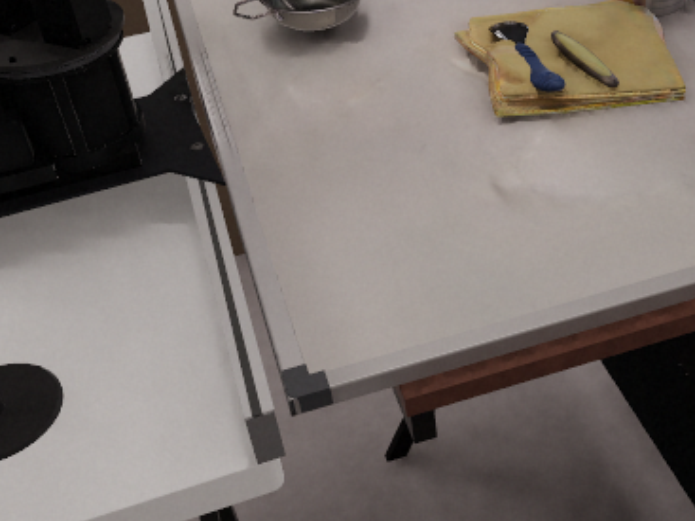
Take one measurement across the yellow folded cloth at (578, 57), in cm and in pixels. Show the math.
True span ≈ 14.7 cm
Opposite edges: (488, 68), (666, 47)
Span in the image = √((666 − 488)² + (68 − 47)²) = 179 px
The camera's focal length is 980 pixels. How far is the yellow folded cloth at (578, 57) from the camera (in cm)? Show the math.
Distance from the camera = focal length × true span ÷ span in the image = 980 × 14.7 ÷ 179 = 80.5 cm
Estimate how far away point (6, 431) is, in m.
0.544
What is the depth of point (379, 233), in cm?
65.9
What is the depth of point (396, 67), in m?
0.826
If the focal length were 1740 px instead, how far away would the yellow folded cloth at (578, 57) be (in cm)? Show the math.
Distance from the camera = focal length × true span ÷ span in the image = 1740 × 14.7 ÷ 179 = 142.9 cm
